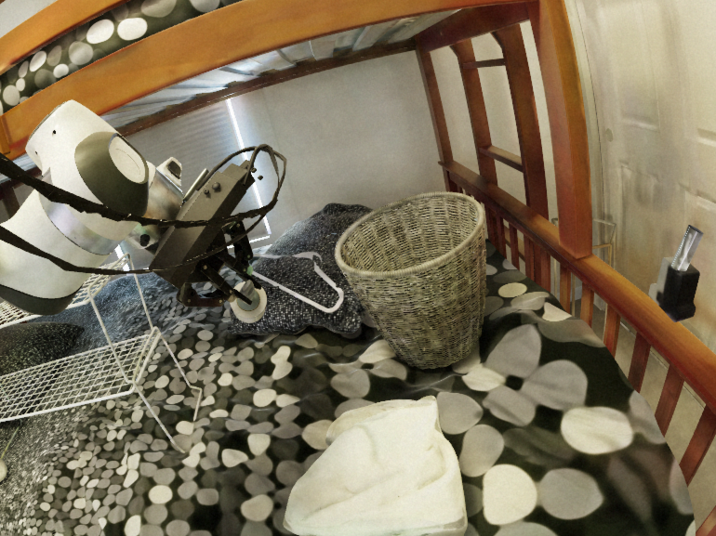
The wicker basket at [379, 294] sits 66.8 cm from the camera.
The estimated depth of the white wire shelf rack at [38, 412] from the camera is 60.5 cm.
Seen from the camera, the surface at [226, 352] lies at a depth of 102.5 cm.
